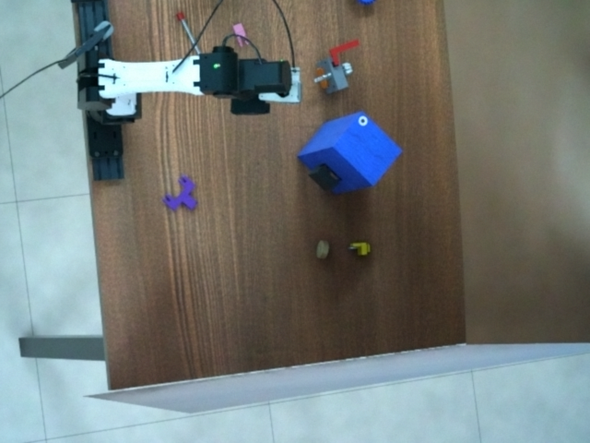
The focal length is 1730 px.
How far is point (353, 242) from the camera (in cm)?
366.9
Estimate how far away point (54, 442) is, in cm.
434.3
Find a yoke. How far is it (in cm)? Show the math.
Position in the image: (188, 189)
Opposite edges: (172, 209), (194, 183)
Size in pixels = √((194 − 172)² + (209 − 183)²) = 34 px
True size ≈ 7.0 cm
Distance = focal length × true size / size in pixels = 1730 × 7.0 / 34 = 356.2 cm
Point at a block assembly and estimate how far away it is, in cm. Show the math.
Position in the image: (336, 82)
Opposite edges: (320, 60), (351, 69)
Size in pixels = √((351 − 320)² + (69 − 60)²) = 32 px
True size ≈ 6.6 cm
Distance = focal length × true size / size in pixels = 1730 × 6.6 / 32 = 356.8 cm
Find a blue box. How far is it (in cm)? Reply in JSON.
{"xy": [347, 155], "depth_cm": 345.6}
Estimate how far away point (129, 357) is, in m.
3.478
